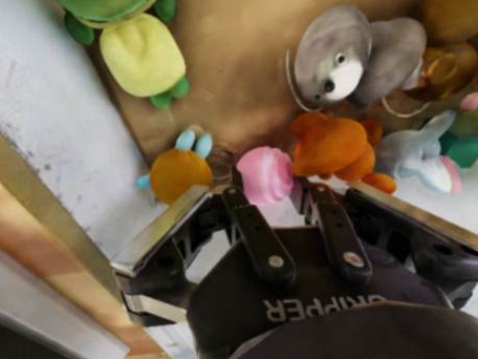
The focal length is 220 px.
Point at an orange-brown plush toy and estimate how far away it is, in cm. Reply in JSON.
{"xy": [187, 168], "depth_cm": 14.1}
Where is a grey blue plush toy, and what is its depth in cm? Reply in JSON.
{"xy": [414, 155], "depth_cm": 15.2}
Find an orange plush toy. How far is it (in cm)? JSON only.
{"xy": [340, 140], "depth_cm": 12.5}
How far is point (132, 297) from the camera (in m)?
0.076
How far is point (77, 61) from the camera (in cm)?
11.0
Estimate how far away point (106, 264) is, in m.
0.112
